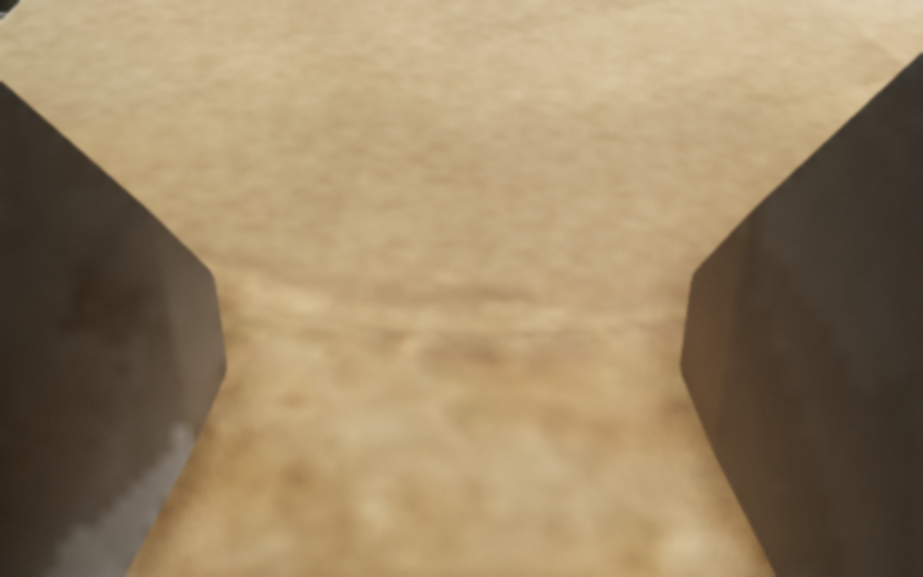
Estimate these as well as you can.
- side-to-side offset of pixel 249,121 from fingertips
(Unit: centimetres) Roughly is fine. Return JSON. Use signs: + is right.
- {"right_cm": -3}
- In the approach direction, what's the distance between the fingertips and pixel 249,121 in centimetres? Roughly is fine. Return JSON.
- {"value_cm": 4}
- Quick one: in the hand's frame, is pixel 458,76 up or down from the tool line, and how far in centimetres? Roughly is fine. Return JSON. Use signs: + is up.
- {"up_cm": 1}
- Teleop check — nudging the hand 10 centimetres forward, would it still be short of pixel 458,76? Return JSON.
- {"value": false}
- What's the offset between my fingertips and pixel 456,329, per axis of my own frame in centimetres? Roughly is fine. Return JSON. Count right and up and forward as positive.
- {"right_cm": 0, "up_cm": -1, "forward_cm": 1}
